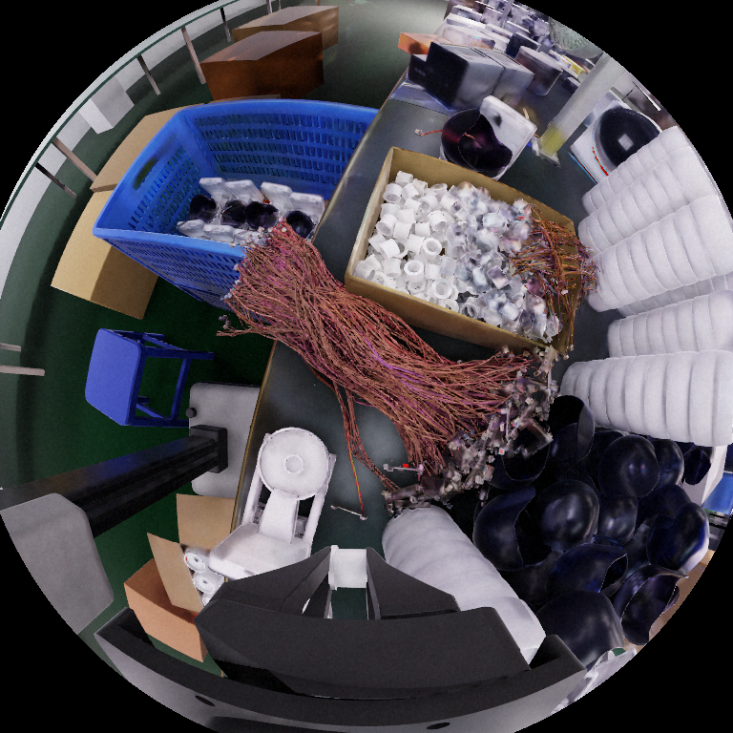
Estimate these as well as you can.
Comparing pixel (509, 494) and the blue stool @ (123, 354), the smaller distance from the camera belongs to pixel (509, 494).
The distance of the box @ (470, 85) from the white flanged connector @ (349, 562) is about 0.77 m.
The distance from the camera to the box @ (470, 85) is 0.33 m.
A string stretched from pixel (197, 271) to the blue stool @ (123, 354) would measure 0.42 m.
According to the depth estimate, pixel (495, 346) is 0.35 m from the camera.
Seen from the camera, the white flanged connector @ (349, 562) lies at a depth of 0.10 m.
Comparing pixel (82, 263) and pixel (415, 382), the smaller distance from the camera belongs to pixel (415, 382).
